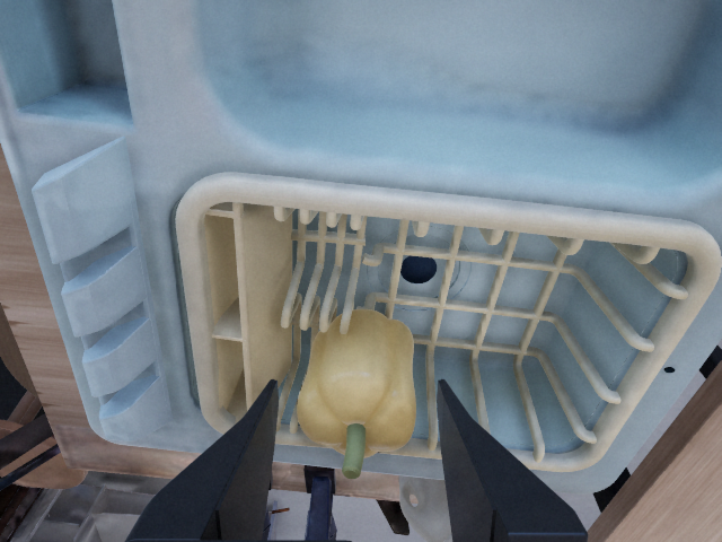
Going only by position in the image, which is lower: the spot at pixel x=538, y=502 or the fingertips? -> The spot at pixel x=538, y=502 is lower in the image.
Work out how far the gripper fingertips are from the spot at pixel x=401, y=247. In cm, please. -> Measured at the fingertips, my distance to the spot at pixel x=401, y=247 is 6.8 cm.
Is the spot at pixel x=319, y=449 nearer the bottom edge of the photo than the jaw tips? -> Yes.
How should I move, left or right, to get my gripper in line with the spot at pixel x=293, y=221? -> The lateral correction needed for the spot at pixel x=293, y=221 is to the left.
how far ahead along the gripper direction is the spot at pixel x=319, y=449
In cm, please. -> The remaining forward travel before the fingers are even with the spot at pixel x=319, y=449 is 2.1 cm.
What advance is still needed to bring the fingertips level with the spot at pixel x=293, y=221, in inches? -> Counting only the direction the gripper points, the spot at pixel x=293, y=221 is ahead of the jaw tips by 1.7 in.
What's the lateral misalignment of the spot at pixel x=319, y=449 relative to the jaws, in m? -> For the fingers to line up with the spot at pixel x=319, y=449, the hand should shift 0.019 m left.
